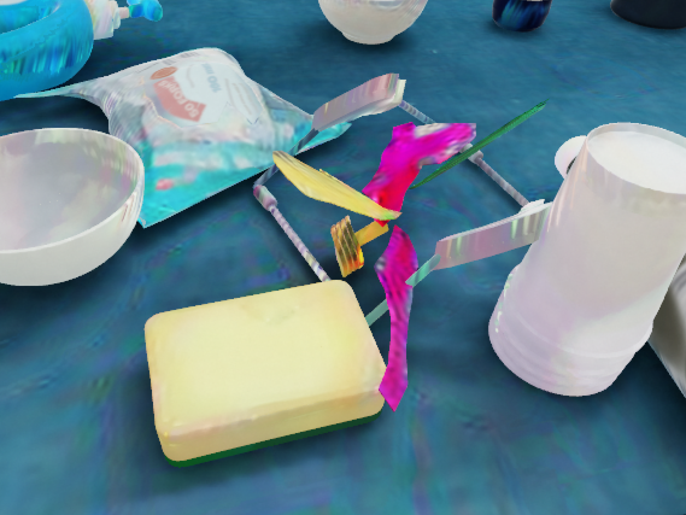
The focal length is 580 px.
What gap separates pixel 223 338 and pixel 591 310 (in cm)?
17.6

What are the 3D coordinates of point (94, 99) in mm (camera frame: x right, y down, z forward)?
(-205, -130, 474)

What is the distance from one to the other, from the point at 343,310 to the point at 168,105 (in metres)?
0.234

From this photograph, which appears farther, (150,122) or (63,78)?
(63,78)

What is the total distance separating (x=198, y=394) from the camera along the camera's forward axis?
0.846 ft

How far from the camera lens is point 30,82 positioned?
483 millimetres

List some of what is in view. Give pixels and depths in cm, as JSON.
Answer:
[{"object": "white bowl", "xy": [84, 180], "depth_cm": 38.4}, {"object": "black teapot", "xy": [657, 6], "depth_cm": 69.9}, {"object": "yellow sponge", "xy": [209, 367], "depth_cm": 27.0}, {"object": "colourful toy", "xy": [398, 153], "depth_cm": 39.2}, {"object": "white container", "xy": [587, 319], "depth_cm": 27.9}]

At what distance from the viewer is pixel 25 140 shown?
0.364 metres

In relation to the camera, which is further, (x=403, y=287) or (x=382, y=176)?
(x=382, y=176)

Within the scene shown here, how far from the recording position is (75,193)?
0.383 meters

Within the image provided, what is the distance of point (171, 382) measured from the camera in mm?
261

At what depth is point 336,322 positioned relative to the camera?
0.976ft

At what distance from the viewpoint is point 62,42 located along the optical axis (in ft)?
1.606

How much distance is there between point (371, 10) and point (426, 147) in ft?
0.825

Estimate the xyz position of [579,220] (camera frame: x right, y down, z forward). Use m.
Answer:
(0.103, -0.016, 0.263)

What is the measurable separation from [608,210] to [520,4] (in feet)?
1.595

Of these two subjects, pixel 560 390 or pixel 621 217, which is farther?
pixel 560 390

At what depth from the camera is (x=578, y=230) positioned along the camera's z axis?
0.264 meters
